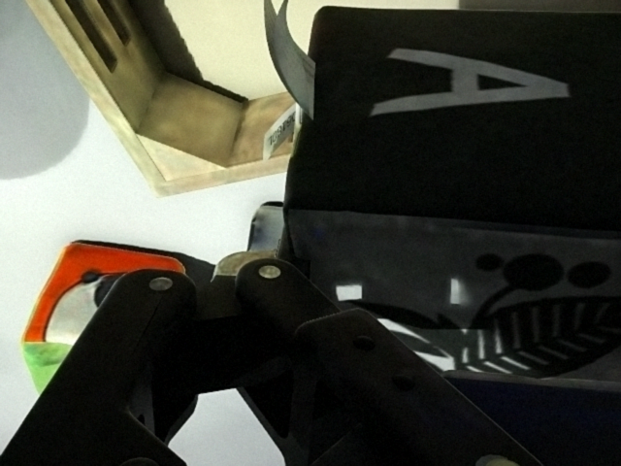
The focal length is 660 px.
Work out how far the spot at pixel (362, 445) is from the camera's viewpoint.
0.085m
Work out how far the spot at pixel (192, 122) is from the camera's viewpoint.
0.306m
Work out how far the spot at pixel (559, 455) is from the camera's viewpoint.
0.085m
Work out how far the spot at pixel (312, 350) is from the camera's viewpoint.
0.096m
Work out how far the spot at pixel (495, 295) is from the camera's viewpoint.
0.130m
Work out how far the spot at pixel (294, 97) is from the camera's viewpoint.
0.134m
